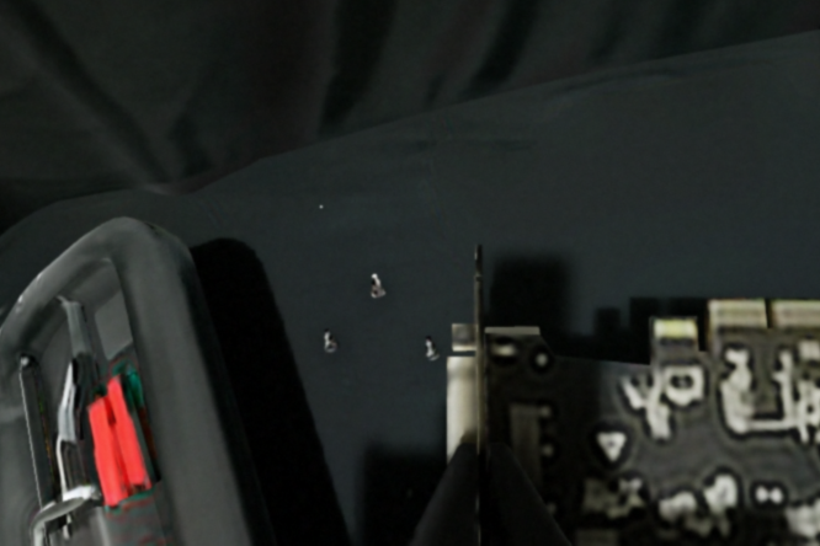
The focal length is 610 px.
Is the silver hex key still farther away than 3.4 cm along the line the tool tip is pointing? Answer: Yes
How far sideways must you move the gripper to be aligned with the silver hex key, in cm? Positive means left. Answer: 13.8
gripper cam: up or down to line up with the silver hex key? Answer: down
